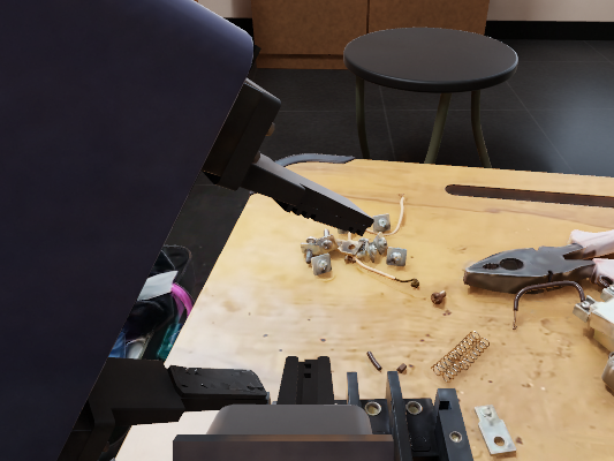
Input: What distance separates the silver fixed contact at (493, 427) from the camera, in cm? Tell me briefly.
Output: Looks like 26.0 cm.
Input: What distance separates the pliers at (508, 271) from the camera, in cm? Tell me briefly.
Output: Looks like 33.3 cm.
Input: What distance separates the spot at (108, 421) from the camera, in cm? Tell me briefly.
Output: Looks like 15.8 cm.
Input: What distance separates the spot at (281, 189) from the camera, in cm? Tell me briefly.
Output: Looks like 15.5 cm.
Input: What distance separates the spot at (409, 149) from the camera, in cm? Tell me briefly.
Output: Looks like 198.4 cm.
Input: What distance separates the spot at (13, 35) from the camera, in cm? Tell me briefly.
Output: Looks like 9.5 cm.
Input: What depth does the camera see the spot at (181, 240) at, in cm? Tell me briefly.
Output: Maybe 156.6 cm.
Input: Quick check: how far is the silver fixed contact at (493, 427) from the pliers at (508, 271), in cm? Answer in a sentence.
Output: They're about 10.8 cm apart.
